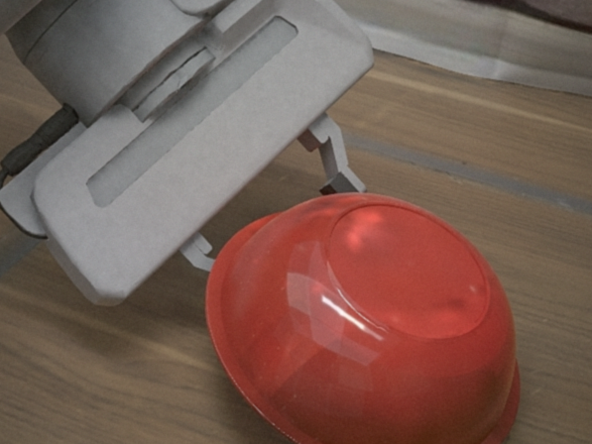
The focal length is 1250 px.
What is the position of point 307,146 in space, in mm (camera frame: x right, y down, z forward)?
(6, -41, 672)

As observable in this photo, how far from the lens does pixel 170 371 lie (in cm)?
63.1

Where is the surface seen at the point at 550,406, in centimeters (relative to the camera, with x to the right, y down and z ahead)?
(12.8, 9.3, 63.0)

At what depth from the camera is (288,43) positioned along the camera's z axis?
656mm

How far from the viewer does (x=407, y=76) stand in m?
0.913

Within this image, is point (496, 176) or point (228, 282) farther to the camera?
point (496, 176)

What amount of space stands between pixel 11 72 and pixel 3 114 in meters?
0.058

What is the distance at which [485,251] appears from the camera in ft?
2.421

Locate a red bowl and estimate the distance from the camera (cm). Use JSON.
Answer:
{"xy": [384, 283], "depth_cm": 57.3}

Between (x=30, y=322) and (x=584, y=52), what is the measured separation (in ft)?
1.446

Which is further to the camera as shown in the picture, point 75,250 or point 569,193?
point 569,193

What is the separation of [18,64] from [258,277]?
14.95 inches

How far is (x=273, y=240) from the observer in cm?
59.1

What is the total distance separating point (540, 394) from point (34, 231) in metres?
0.267

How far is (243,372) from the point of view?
0.574m

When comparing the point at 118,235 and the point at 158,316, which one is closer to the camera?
the point at 118,235

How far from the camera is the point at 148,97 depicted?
2.022 ft

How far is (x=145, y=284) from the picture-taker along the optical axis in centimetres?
68.8
